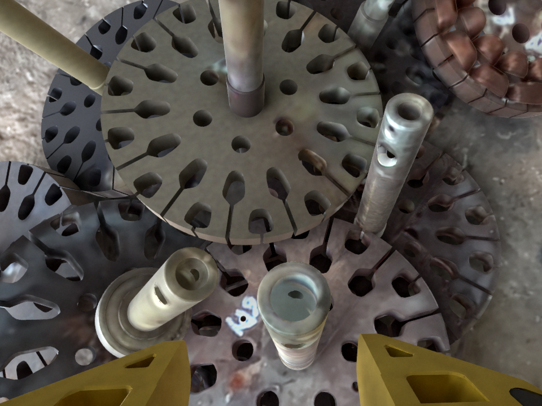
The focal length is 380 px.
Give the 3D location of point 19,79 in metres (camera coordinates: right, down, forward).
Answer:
(-0.188, -0.093, 0.301)

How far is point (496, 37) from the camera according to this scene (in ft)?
0.706

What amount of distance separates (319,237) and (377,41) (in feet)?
0.444

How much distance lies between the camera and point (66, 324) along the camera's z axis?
0.181m

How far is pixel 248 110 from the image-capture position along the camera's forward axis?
0.607 feet

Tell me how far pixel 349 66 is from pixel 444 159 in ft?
0.274

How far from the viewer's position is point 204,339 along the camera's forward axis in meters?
0.181

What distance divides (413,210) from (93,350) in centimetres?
18.2

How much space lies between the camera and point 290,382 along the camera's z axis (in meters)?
0.169

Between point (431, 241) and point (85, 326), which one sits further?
point (431, 241)

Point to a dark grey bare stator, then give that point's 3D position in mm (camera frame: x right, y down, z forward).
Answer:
(161, 304), at (-34, 31, 120)

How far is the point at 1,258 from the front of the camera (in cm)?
18.0

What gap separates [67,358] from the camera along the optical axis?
17.6 cm

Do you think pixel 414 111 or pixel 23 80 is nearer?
pixel 414 111

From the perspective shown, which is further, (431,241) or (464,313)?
(464,313)

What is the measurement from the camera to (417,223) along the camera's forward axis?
212 millimetres

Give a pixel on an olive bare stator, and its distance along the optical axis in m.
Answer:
[230,101], 0.186 m

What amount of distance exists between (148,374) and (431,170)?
0.662 feet

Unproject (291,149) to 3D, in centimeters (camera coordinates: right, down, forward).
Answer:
(1.0, -2.6, 18.7)
